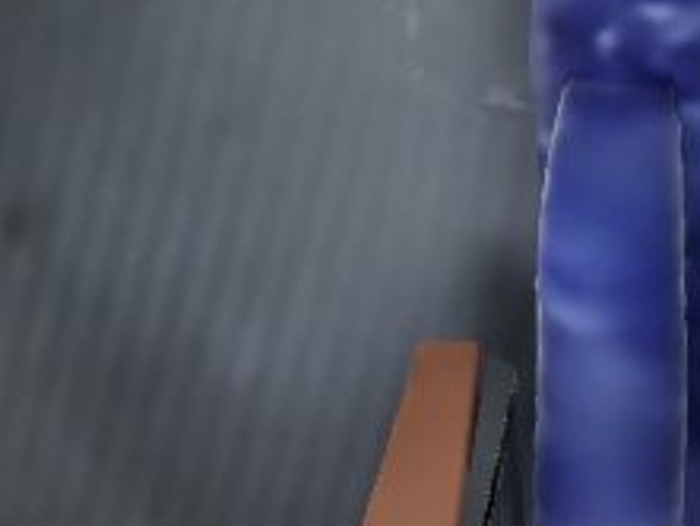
Of the pair the blue articulating paper strip @ 650,404 and the surface at 121,270, the one farther out is the surface at 121,270.
Of the pair the surface at 242,166 and the surface at 673,426, the one farther out is the surface at 242,166.
The direct distance between the surface at 194,166 and the blue articulating paper strip @ 650,404 works out to 46 mm.
The surface at 194,166 has a depth from the camera of 110 mm.
The camera depth at the surface at 87,172 is 111 mm.
The estimated distance from the surface at 87,172 to the surface at 673,426 is 54 mm.
By my estimate, the surface at 315,277 is 110 mm from the camera.
The distance from the camera to the surface at 125,258 is 113 mm.
